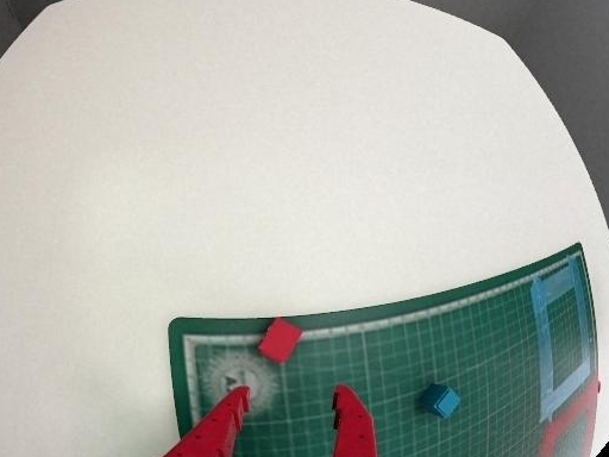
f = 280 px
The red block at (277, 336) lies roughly 32 mm from the fingertips.
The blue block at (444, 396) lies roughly 101 mm from the fingertips.
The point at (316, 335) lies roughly 52 mm from the fingertips.
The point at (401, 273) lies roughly 111 mm from the fingertips.
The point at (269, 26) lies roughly 333 mm from the fingertips.
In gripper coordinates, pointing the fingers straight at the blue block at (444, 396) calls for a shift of 92 mm right and 38 mm down.
